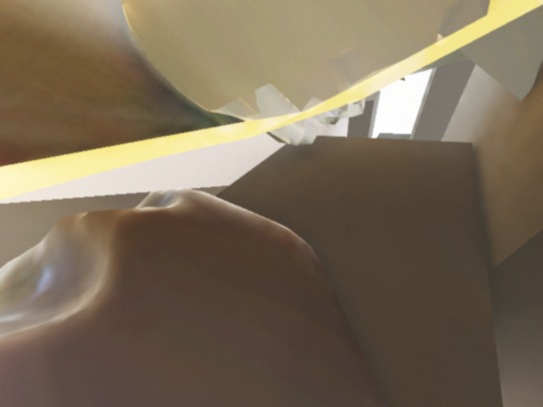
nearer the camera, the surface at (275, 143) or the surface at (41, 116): the surface at (41, 116)
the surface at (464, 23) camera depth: 39 mm
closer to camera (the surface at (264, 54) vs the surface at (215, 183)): the surface at (264, 54)
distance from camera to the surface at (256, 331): 22 mm
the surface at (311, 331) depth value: 25 mm
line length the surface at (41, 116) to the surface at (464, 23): 103 mm
